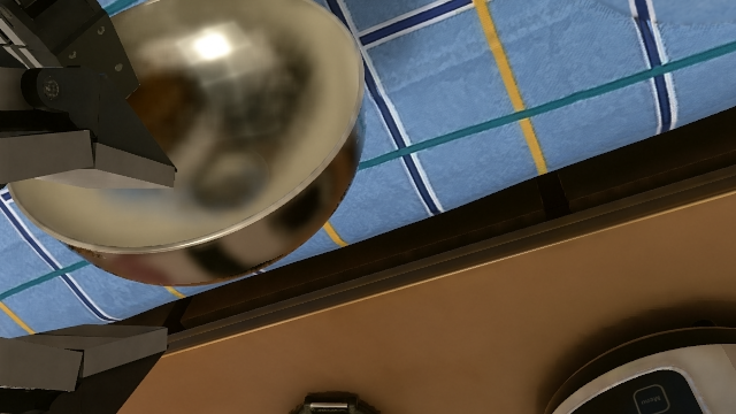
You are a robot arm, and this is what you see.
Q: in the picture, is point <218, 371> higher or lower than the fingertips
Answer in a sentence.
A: Point <218, 371> is lower in the picture.
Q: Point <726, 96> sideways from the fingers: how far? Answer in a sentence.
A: The left/right displacement of point <726, 96> relative to the tool tip is 0.262 m to the right.
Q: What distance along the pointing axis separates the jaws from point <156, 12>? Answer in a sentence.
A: Counting only the direction the gripper points, point <156, 12> is ahead of the jaw tips by 0.062 m.
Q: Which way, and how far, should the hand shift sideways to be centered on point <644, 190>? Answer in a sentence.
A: The TCP must translate sideways to align with point <644, 190>, by 0.225 m to the right.
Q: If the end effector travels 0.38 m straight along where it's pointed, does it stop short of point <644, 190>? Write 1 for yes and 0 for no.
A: 0
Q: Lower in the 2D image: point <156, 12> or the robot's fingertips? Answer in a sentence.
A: The robot's fingertips are lower in the 2D image.
